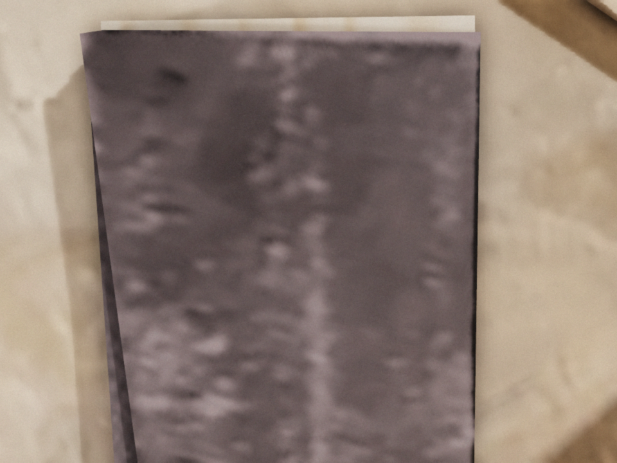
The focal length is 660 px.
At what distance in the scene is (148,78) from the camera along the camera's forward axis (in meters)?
0.111

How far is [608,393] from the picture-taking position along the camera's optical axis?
13.2cm

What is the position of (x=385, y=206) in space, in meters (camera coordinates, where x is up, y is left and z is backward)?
(0.004, -0.013, -0.115)

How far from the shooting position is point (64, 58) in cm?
12.4

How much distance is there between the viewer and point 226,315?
0.382ft

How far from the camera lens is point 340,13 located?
4.81 inches

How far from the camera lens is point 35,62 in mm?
124

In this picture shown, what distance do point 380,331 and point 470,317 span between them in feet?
0.053

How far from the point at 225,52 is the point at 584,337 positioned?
8.8cm

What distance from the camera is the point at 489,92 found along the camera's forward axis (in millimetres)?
124

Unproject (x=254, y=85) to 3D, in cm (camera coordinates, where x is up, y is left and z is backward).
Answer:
(2.5, 0.9, -11.2)

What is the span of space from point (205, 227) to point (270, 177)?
0.014 m

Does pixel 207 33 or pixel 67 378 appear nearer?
pixel 207 33

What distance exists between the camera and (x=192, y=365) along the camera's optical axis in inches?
4.62

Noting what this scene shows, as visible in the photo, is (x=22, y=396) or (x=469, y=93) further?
(x=22, y=396)
